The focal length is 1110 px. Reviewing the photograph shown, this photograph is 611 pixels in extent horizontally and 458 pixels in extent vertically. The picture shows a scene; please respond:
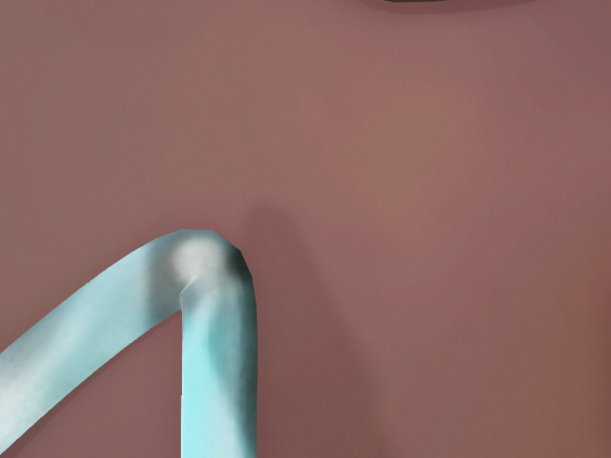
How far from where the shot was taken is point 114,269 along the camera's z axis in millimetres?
166

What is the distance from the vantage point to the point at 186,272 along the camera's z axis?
165mm

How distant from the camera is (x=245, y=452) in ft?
0.54

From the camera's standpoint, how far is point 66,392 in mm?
166

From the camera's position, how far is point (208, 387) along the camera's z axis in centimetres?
16.3

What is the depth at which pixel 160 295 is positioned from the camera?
166mm

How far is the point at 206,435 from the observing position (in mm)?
163

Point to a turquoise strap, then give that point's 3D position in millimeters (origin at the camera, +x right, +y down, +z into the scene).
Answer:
(171, 265), at (-20, 5, 166)

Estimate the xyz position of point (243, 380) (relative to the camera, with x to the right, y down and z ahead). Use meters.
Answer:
(-0.009, 0.023, 0.165)

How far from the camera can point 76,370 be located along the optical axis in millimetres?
166
